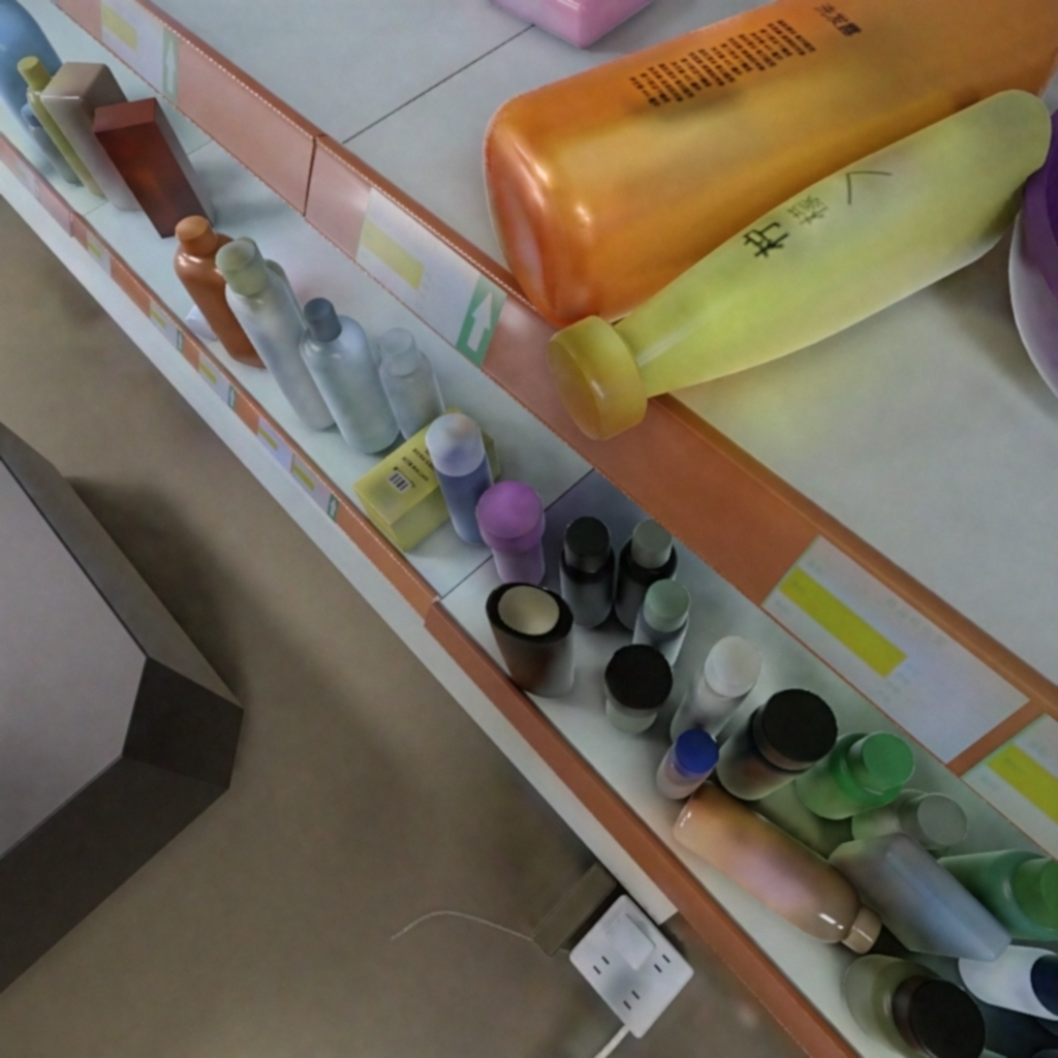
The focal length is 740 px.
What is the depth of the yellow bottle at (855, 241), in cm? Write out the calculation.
Actual size ≈ 18.7 cm
Opposite edges: (560, 397), (1049, 140)
Size in the image = √((1049 - 560)² + (397 - 140)²) = 552 px
Distance from the camera = focal length · actual size / size in the image = 740 · 18.7 / 552 = 25.1 cm
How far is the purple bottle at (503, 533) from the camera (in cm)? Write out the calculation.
Actual size ≈ 6.1 cm
Opposite edges: (481, 533), (543, 533)
Size in the image = 543 - 481 = 62 px
Distance from the camera = focal length · actual size / size in the image = 740 · 6.1 / 62 = 72.8 cm
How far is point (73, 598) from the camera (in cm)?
69.8
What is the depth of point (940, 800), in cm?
57.7
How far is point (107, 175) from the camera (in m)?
1.098
